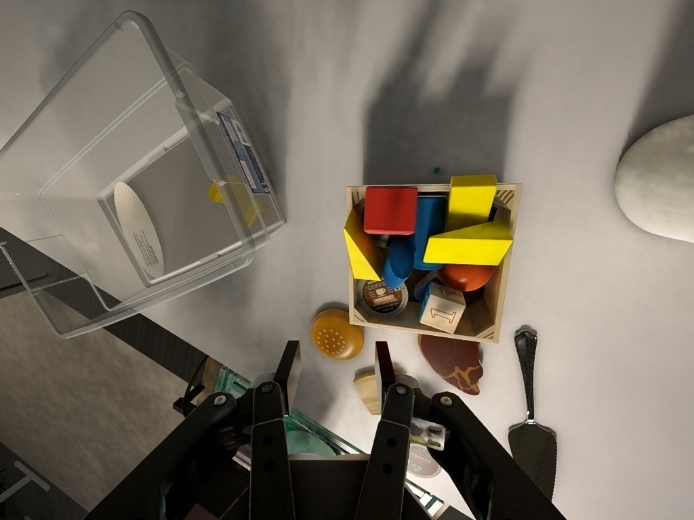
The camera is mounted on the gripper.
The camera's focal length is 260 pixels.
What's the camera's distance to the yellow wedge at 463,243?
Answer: 19.7 cm
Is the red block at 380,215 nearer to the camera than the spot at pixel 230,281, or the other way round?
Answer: The red block at 380,215
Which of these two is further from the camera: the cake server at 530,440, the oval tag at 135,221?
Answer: The oval tag
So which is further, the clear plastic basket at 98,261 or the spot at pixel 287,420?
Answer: The spot at pixel 287,420
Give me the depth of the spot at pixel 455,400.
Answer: 11.4 cm
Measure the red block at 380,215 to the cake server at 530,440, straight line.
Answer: 31.5 cm
